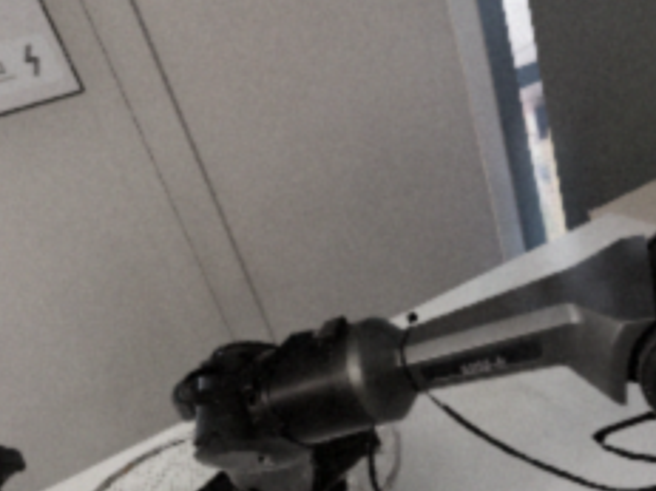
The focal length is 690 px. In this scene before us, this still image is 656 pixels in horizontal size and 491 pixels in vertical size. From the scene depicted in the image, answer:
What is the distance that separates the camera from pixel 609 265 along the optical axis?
307mm

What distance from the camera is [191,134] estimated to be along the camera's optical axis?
1250 millimetres

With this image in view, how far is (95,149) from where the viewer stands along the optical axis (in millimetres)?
1206

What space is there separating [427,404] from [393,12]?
83.7 cm

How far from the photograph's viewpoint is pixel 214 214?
1292 millimetres

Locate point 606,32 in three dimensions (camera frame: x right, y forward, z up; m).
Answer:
(0.624, 1.489, 0.475)

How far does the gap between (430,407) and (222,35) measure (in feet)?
2.529

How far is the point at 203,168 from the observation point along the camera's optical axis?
1.267 metres

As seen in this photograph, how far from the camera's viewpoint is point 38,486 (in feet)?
4.241

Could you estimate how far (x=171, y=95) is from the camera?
122.4 cm

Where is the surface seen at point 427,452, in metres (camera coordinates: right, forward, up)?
(0.101, 0.669, -0.208)

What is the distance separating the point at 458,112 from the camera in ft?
4.632

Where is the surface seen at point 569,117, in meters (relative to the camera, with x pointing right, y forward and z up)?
(0.547, 1.505, 0.287)

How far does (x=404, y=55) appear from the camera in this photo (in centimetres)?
134.6
